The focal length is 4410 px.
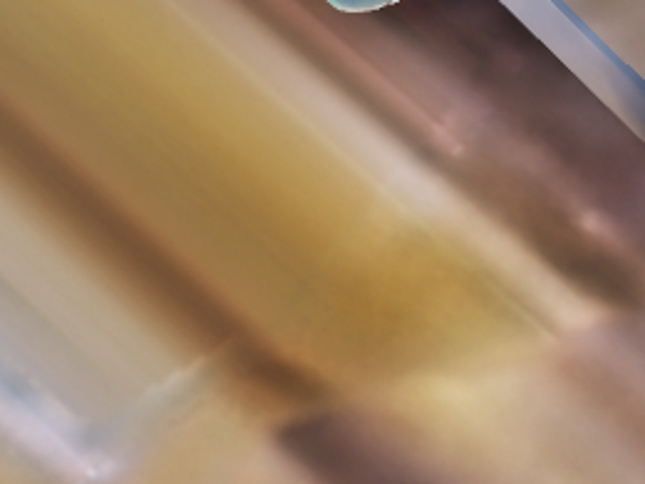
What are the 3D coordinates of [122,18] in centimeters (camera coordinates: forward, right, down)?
(75.2, -3.4, -3.8)

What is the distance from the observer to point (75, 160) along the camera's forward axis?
0.742 meters

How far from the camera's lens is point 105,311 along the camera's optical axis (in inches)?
28.78

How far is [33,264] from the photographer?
73.5 centimetres

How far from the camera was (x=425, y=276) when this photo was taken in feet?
2.393

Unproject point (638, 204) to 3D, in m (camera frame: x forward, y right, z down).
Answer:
(0.732, 0.052, -0.006)

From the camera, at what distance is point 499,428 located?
71.8 cm

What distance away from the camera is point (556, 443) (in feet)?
2.350

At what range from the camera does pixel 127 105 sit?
74.5 centimetres

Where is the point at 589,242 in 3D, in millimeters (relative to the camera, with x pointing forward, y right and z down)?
(730, 44, 0)

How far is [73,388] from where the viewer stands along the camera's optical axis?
0.726m

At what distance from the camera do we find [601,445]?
0.716 m

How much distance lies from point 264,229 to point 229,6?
1.65 inches
